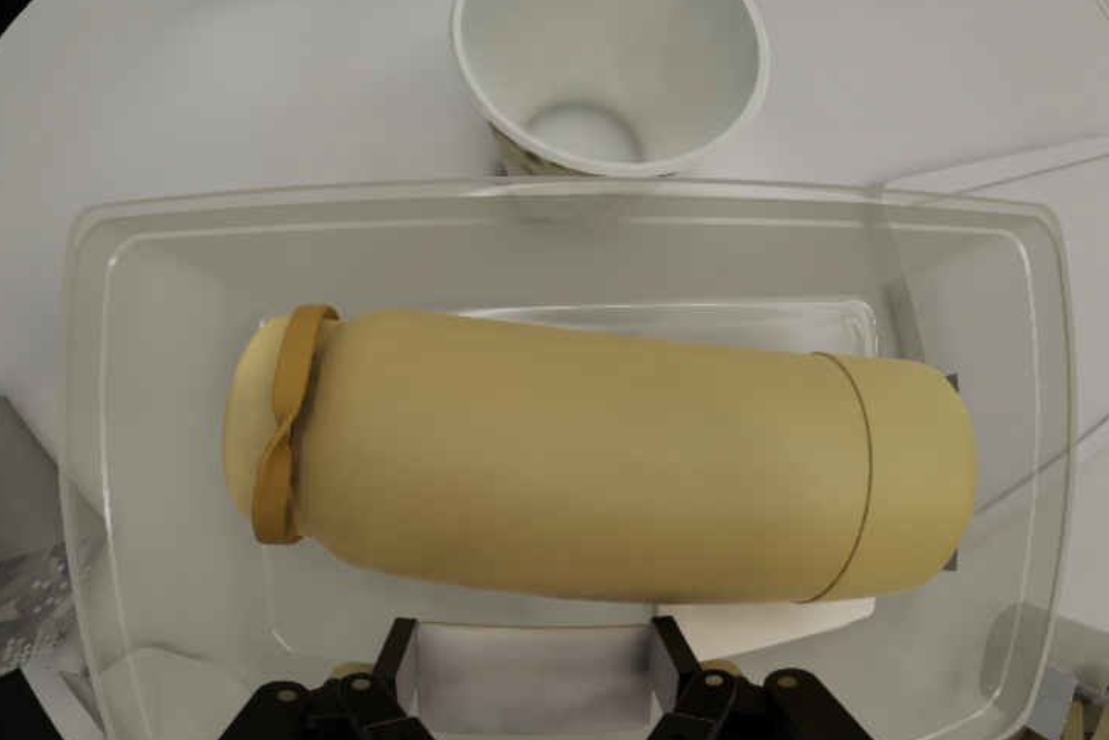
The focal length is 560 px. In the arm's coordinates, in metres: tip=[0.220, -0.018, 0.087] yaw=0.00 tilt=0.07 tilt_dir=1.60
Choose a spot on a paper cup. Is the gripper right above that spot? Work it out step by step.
Paper cup: pixel (592, 86)
Going straight down, the gripper lands at: (530, 581)
Error right in the image ≈ 0.027 m
Error up in the image ≈ 0.210 m
Image right, in the arm's axes = (cos(yaw), sin(yaw)) = (cos(0.00), sin(0.00)) = (1.000, 0.000)
Image up, in the arm's axes = (-sin(yaw), cos(yaw)) = (0.000, 1.000)
Move = error right × image right + error up × image up = 0.027 × (1.000, 0.000) + 0.210 × (0.000, 1.000) = (0.027, 0.210) m
Goal = tip + move = (0.220, -0.018) + (0.027, 0.210) = (0.247, 0.192) m
Length of the move = √(0.027² + 0.210²) = 0.212 m
Lined up (within 0.02 m)? 0.212 ≥ 0.02, so no
